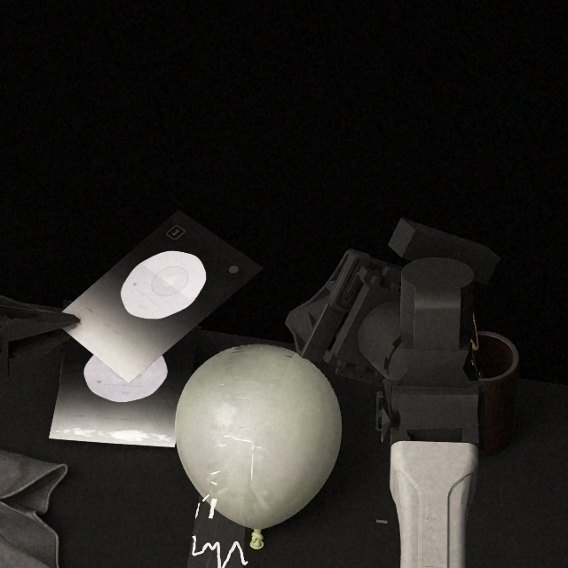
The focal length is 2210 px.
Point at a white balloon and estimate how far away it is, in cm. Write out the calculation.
Pixel: (308, 454)
Endpoints: (198, 368), (318, 492)
Apparent span = √((318 - 198)² + (492 - 368)²) = 173 px
Physical span ≈ 16.8 cm
Depth = focal length · physical span / apparent span = 2210 · 16.8 / 173 = 214.6 cm
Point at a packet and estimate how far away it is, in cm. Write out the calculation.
Pixel: (152, 317)
Endpoints: (91, 352), (210, 248)
Apparent span = √((210 - 91)² + (352 - 248)²) = 158 px
Physical span ≈ 14.8 cm
Depth = focal length · physical span / apparent span = 2210 · 14.8 / 158 = 207.0 cm
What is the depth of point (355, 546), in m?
2.183
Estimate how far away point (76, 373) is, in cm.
233.6
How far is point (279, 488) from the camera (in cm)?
212.3
